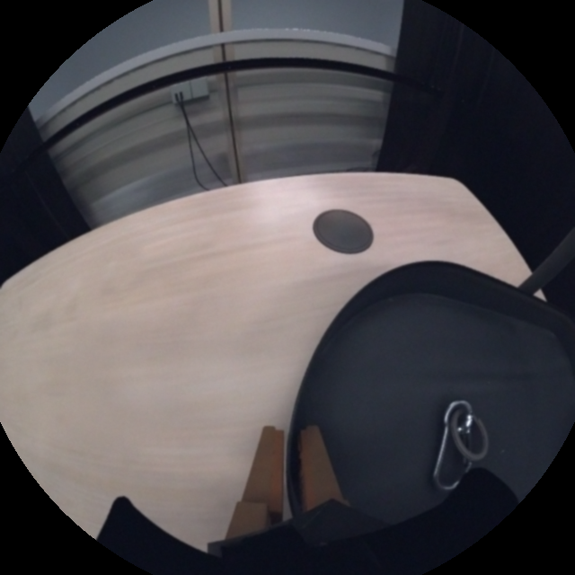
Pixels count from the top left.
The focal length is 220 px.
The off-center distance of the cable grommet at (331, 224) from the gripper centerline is 34 millimetres to the right.
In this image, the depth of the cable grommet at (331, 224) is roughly 166 millimetres.
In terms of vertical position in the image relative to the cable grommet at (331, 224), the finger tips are further down.
